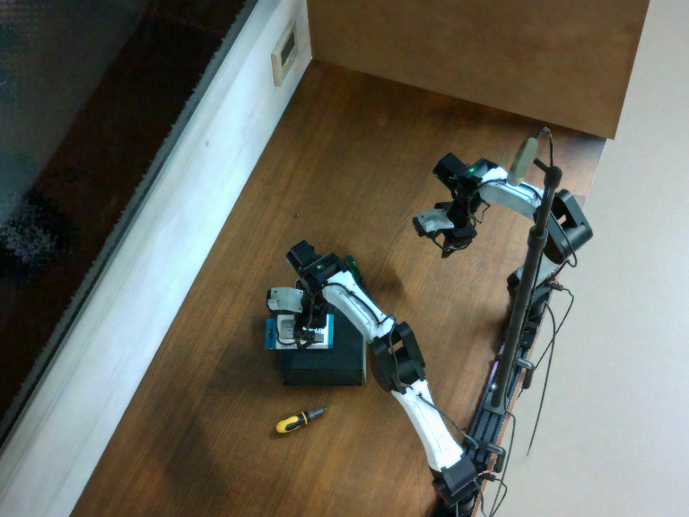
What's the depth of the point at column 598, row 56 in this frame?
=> 2.89 meters
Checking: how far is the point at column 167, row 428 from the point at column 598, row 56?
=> 1.31 meters
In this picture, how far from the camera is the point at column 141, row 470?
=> 2.69 meters
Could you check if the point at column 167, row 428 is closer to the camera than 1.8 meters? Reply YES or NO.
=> NO
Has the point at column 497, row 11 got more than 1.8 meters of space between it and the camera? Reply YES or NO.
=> YES
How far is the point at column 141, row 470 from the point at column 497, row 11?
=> 1.33 meters
